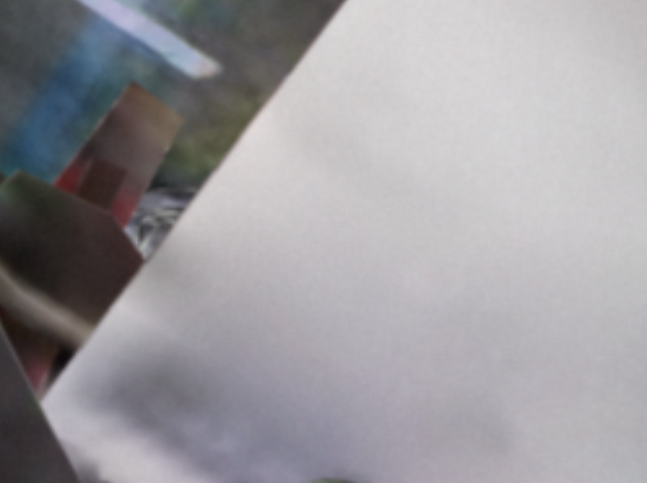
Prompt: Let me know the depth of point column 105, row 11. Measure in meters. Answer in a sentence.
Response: The camera sees point column 105, row 11 at a depth of 1.049 meters.

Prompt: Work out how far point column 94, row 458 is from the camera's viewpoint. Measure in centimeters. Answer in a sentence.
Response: From where the picture was taken, point column 94, row 458 is about 21.9 centimeters away.

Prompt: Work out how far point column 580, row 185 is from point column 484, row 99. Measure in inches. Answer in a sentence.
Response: The straight-line distance between point column 580, row 185 and point column 484, row 99 is 0.8 inches.

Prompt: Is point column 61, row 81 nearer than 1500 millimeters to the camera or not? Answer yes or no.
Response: yes

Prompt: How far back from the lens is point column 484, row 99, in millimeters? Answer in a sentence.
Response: From the viewpoint of this photo, point column 484, row 99 is 192 millimeters away.

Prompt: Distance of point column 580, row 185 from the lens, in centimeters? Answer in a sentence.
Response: Point column 580, row 185 is at a depth of 19.6 centimeters.

